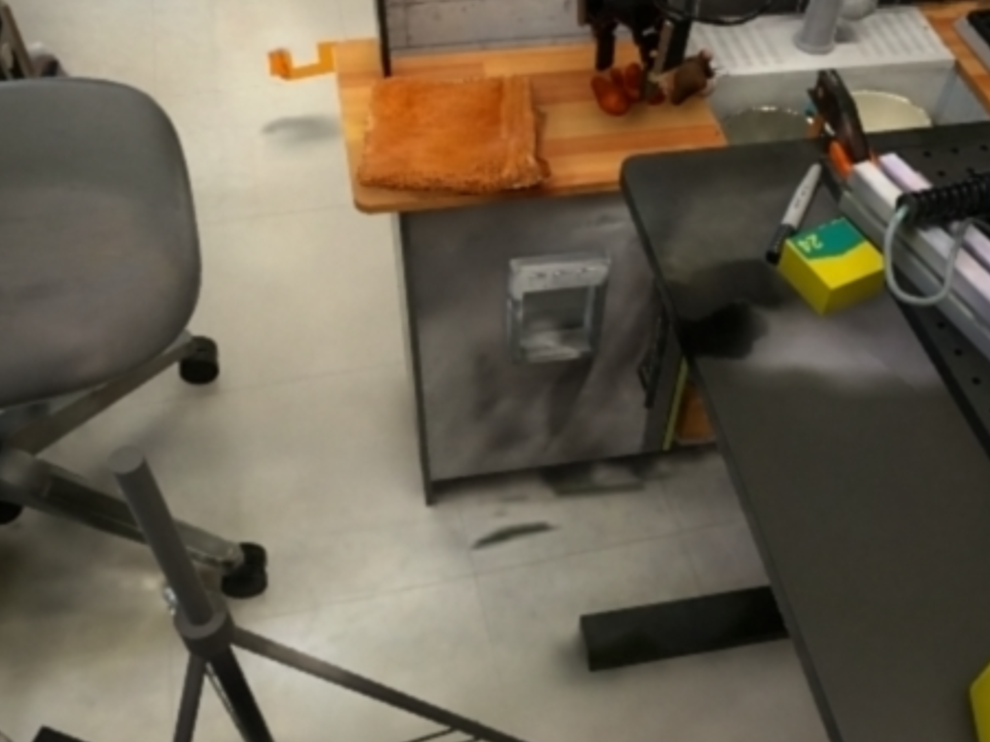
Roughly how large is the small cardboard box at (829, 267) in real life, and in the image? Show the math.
Real span ≈ 6.2 cm
Edges: (792, 283), (875, 249)
Apparent span = √((875 - 792)² + (283 - 249)²) = 90 px
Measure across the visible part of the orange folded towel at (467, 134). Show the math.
Real span ≈ 17.5 cm
Edges: (364, 136), (537, 133)
Apparent span = √((537 - 364)² + (136 - 133)²) = 173 px
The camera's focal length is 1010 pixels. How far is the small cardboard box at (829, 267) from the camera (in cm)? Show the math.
Depth = focal length × real span / apparent span = 1010 × 6.2 / 90 = 69.6 cm
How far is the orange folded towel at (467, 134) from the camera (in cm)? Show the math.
Depth = focal length × real span / apparent span = 1010 × 17.5 / 173 = 102.2 cm
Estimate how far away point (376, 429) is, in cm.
152.9
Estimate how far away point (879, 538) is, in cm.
59.9
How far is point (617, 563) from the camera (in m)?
1.40
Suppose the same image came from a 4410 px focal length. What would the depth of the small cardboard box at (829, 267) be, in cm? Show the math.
Depth = focal length × real span / apparent span = 4410 × 6.2 / 90 = 303.8 cm
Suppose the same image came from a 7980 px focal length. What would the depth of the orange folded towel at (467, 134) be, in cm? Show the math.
Depth = focal length × real span / apparent span = 7980 × 17.5 / 173 = 807.2 cm
